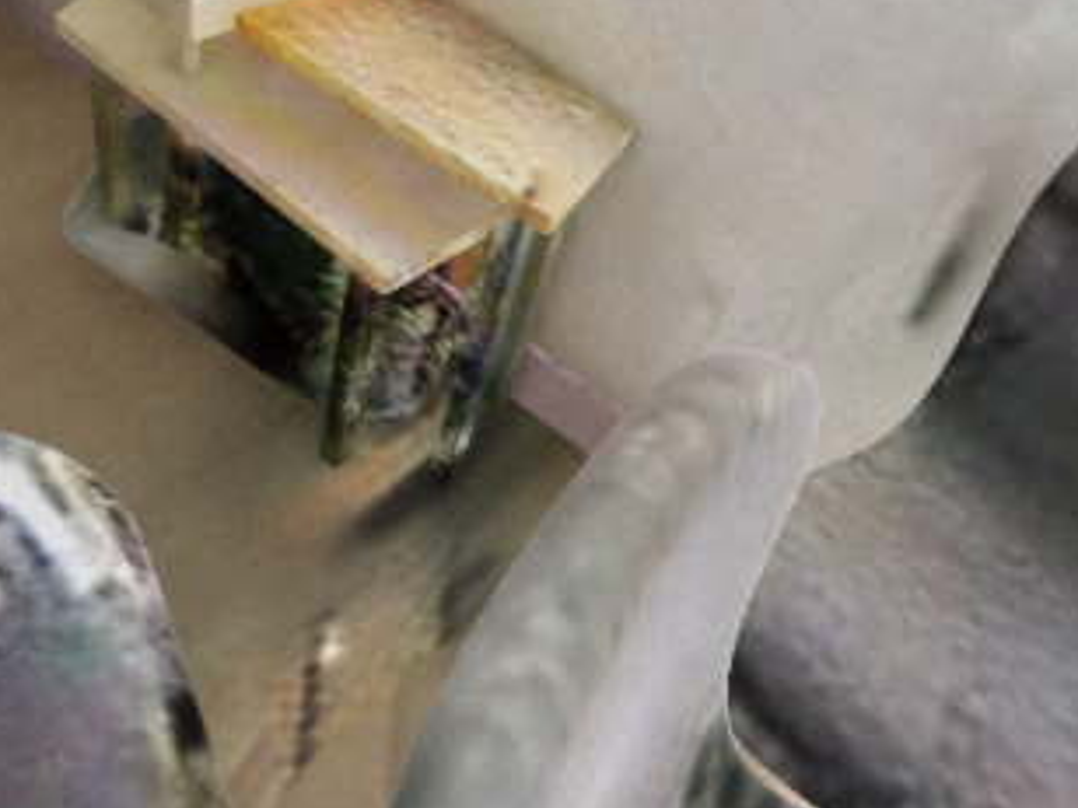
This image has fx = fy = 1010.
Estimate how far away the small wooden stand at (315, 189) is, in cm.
120.6
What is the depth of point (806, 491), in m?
0.79
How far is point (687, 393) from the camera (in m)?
0.30
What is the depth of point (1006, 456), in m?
0.85
